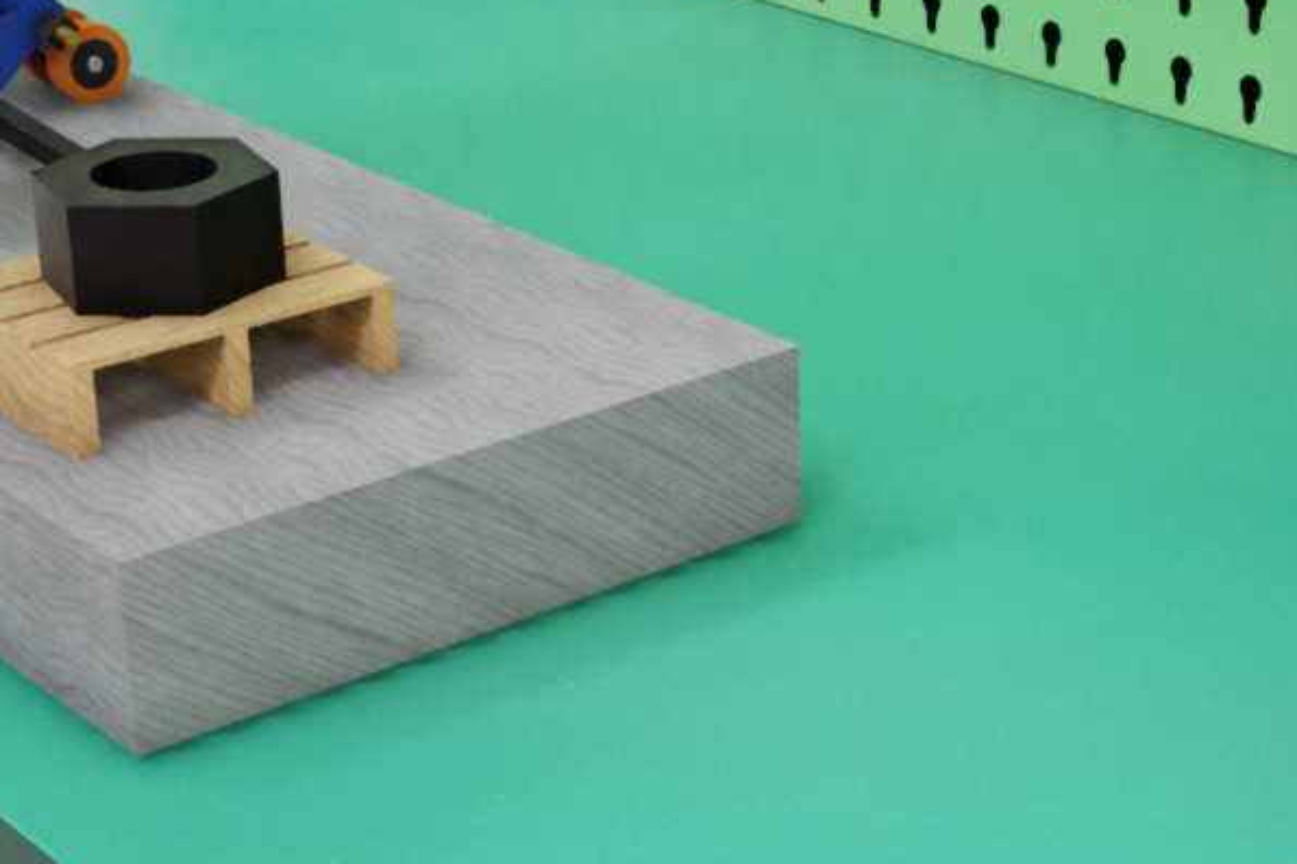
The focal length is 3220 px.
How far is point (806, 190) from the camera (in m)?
1.706
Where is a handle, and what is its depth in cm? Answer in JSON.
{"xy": [38, 140], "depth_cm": 150.1}
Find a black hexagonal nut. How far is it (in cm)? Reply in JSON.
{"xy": [103, 231], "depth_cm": 121.1}
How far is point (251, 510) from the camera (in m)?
1.148
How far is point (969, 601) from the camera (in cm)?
124.1
